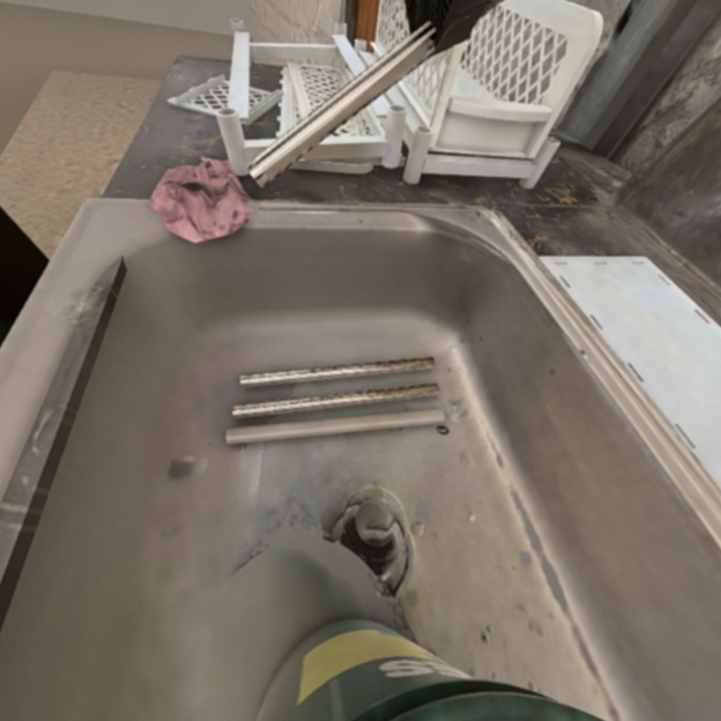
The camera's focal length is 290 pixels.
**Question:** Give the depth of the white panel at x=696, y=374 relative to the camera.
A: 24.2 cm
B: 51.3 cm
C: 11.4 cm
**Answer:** A: 24.2 cm

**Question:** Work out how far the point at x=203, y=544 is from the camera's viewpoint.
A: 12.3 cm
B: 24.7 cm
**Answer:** B: 24.7 cm

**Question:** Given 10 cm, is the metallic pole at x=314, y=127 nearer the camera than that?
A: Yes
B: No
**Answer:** B: No

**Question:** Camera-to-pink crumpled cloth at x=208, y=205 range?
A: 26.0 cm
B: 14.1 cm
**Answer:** A: 26.0 cm

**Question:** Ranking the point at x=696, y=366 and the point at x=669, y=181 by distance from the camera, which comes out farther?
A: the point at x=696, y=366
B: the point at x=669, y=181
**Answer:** B: the point at x=669, y=181

